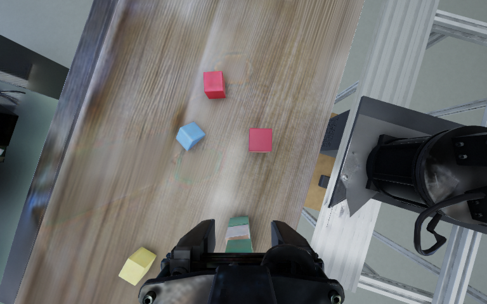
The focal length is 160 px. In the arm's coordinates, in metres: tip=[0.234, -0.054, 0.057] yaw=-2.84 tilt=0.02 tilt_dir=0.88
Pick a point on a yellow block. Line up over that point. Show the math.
Yellow block: at (132, 267)
Going straight down, the gripper lands at: (244, 199)
Gap right in the picture: about -0.162 m
Gap up in the picture: about -0.090 m
Picture right, in the arm's axes = (cos(yaw), sin(yaw)) = (cos(-2.84), sin(-2.84)) = (-0.955, -0.297)
Picture up, in the arm's axes = (-sin(yaw), cos(yaw)) = (0.297, -0.955)
Move = gap right * picture right + gap up * picture up = -0.162 * (-0.955, -0.297) + (-0.090) * (0.297, -0.955) = (0.128, 0.134) m
Target = tip + move = (0.234, -0.054) + (0.128, 0.134) = (0.362, 0.080) m
Length of the move = sqrt(0.128^2 + 0.134^2) = 0.185 m
Lined up to begin with (within 0.02 m)? 0.185 >= 0.02, so no
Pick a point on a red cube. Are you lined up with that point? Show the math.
Red cube: at (214, 87)
Going straight down, the gripper lands at: (244, 199)
Gap right in the picture: about -0.044 m
Gap up in the picture: about 0.173 m
Picture right, in the arm's axes = (cos(yaw), sin(yaw)) = (cos(-2.84), sin(-2.84)) = (-0.955, -0.297)
Picture up, in the arm's axes = (-sin(yaw), cos(yaw)) = (0.297, -0.955)
Move = gap right * picture right + gap up * picture up = -0.044 * (-0.955, -0.297) + 0.173 * (0.297, -0.955) = (0.093, -0.152) m
Target = tip + move = (0.234, -0.054) + (0.093, -0.152) = (0.327, -0.206) m
Length of the move = sqrt(0.093^2 + (-0.152)^2) = 0.178 m
Lined up (within 0.02 m)? 0.178 >= 0.02, so no
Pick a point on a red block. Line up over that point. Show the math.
Red block: at (260, 144)
Going straight down, the gripper lands at: (244, 199)
Gap right in the picture: about 0.021 m
Gap up in the picture: about 0.086 m
Picture right, in the arm's axes = (cos(yaw), sin(yaw)) = (cos(-2.84), sin(-2.84)) = (-0.955, -0.297)
Picture up, in the arm's axes = (-sin(yaw), cos(yaw)) = (0.297, -0.955)
Move = gap right * picture right + gap up * picture up = 0.021 * (-0.955, -0.297) + 0.086 * (0.297, -0.955) = (0.005, -0.088) m
Target = tip + move = (0.234, -0.054) + (0.005, -0.088) = (0.239, -0.142) m
Length of the move = sqrt(0.005^2 + (-0.088)^2) = 0.088 m
Lined up to begin with (within 0.02 m)? 0.088 >= 0.02, so no
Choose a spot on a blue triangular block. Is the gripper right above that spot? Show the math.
Blue triangular block: at (191, 132)
Going straight down, the gripper lands at: (244, 199)
Gap right in the picture: about -0.083 m
Gap up in the picture: about 0.109 m
Picture right, in the arm's axes = (cos(yaw), sin(yaw)) = (cos(-2.84), sin(-2.84)) = (-0.955, -0.297)
Picture up, in the arm's axes = (-sin(yaw), cos(yaw)) = (0.297, -0.955)
Move = gap right * picture right + gap up * picture up = -0.083 * (-0.955, -0.297) + 0.109 * (0.297, -0.955) = (0.112, -0.079) m
Target = tip + move = (0.234, -0.054) + (0.112, -0.079) = (0.346, -0.133) m
Length of the move = sqrt(0.112^2 + (-0.079)^2) = 0.137 m
Lined up (within 0.02 m)? 0.137 >= 0.02, so no
